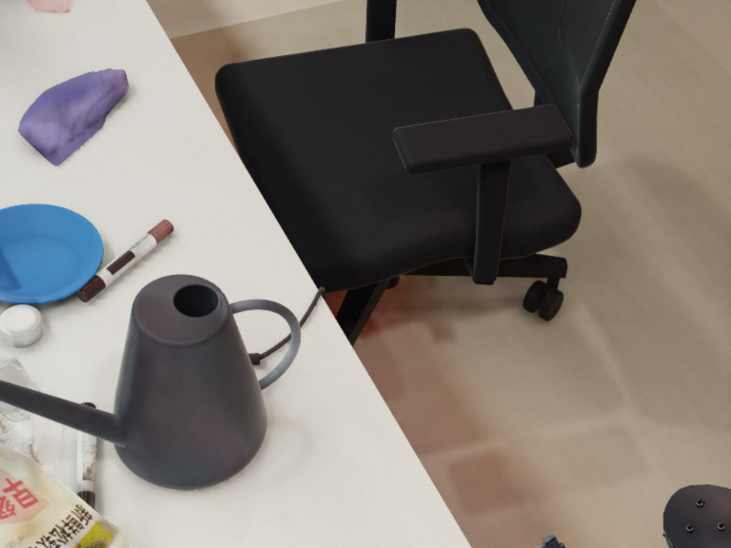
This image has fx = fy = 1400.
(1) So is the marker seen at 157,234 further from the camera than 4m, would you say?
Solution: Nope
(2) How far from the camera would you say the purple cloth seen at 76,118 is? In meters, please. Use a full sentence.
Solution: The purple cloth seen at 76,118 has a depth from the camera of 1.67m.
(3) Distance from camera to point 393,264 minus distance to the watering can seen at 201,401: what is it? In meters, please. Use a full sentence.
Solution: The range offset of point 393,264 beyond the watering can seen at 201,401 is 0.83m.
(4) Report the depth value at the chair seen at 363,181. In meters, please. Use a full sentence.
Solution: The range from the camera to the chair seen at 363,181 is 2.15m.
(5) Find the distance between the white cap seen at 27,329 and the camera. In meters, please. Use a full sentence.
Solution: The distance between the camera and the white cap seen at 27,329 comes out to 1.42m.
